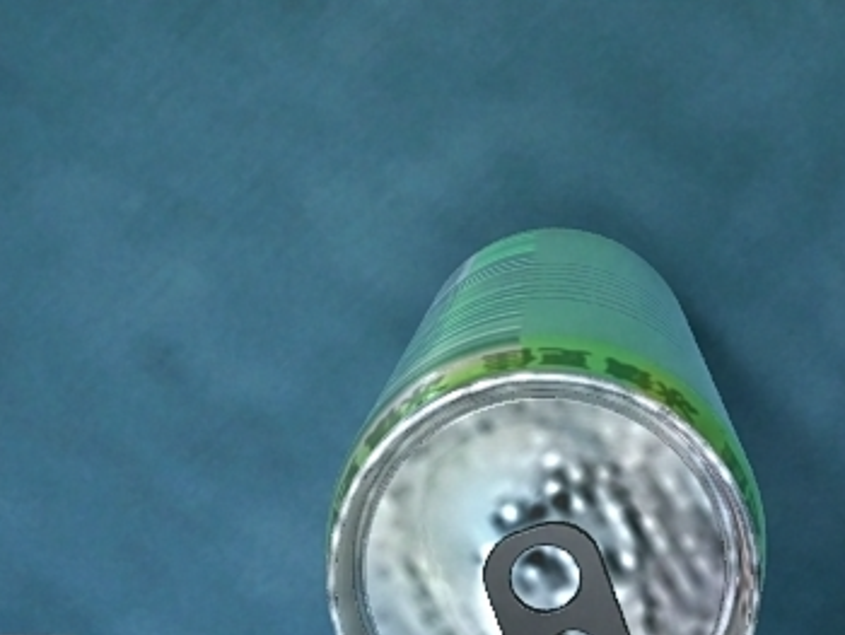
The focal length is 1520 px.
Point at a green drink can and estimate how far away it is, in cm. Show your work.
Location: (602, 544)
Edges: (328, 608), (733, 431)
Size in the image = sqrt((733 - 328)^2 + (608 - 431)^2) = 442 px
Physical size: about 5.6 cm
Distance from the camera = focal length * physical size / size in the image = 1520 * 5.6 / 442 = 19.3 cm
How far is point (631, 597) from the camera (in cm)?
19.3
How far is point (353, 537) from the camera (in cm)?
19.3
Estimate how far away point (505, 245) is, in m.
0.303
